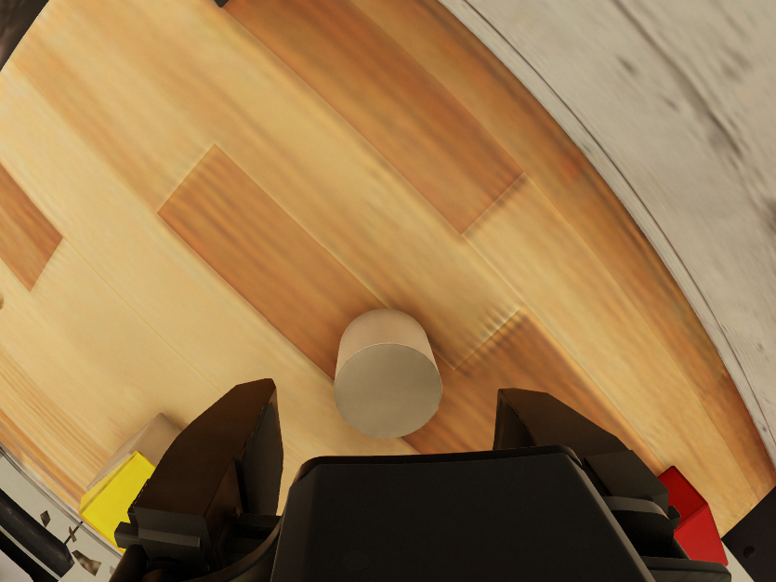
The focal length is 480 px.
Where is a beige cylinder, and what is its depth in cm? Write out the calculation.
Position in the image: (396, 376)
Edges: (335, 373), (439, 373)
Size in pixels = 439 - 335 = 104 px
Real size ≈ 2.7 cm
Depth = focal length × real size / size in pixels = 480 × 2.7 / 104 = 12.5 cm
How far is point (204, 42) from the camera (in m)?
0.13
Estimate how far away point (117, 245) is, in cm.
14.3
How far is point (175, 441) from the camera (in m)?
0.08
